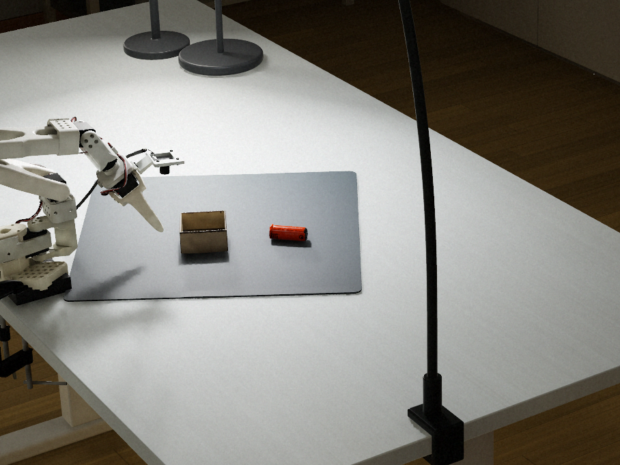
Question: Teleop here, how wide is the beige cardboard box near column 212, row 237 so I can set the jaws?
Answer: approximately 0.06 m

